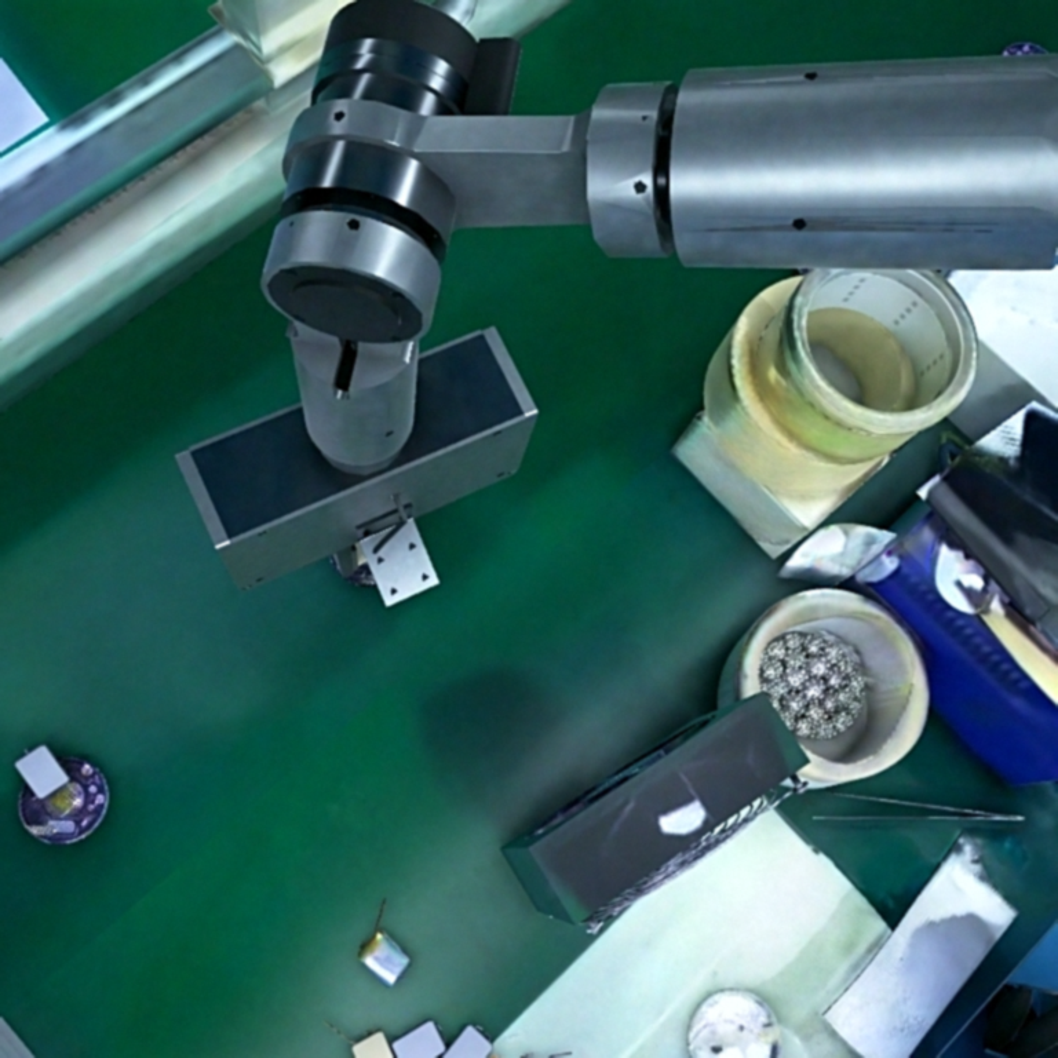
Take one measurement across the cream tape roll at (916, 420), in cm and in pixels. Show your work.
Real span ≈ 9.5 cm
Opposite edges: (784, 352), (977, 352)
Apparent span = 977 − 784 = 193 px
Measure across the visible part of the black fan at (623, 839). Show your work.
Real span ≈ 15.2 cm
Opposite edges: (531, 901), (789, 730)
Apparent span = √((789 − 531)² + (901 − 730)²) = 310 px
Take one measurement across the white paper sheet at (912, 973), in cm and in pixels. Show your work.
Real span ≈ 12.1 cm
Opposite edges: (855, 1049), (987, 875)
Apparent span = √((987 − 855)² + (1049 − 875)²) = 218 px
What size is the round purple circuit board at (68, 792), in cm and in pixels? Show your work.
Real span ≈ 4.3 cm
Opposite edges: (19, 797), (107, 789)
Apparent span = √((107 − 19)² + (797 − 789)²) = 88 px
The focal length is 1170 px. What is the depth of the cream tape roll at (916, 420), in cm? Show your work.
Depth = focal length × real span ÷ apparent span = 1170 × 9.5 ÷ 193 = 57.6 cm
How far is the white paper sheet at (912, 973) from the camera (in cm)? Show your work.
Depth = focal length × real span ÷ apparent span = 1170 × 12.1 ÷ 218 = 64.9 cm
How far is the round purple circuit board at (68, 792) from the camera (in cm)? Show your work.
Depth = focal length × real span ÷ apparent span = 1170 × 4.3 ÷ 88 = 57.2 cm
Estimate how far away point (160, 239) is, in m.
0.688
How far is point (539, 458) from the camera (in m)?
0.684
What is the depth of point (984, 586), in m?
0.595
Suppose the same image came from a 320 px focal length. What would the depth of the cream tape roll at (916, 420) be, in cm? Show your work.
Depth = focal length × real span ÷ apparent span = 320 × 9.5 ÷ 193 = 15.8 cm
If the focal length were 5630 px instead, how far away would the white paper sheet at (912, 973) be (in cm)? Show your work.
Depth = focal length × real span ÷ apparent span = 5630 × 12.1 ÷ 218 = 312.5 cm
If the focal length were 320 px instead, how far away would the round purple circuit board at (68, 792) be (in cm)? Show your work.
Depth = focal length × real span ÷ apparent span = 320 × 4.3 ÷ 88 = 15.6 cm
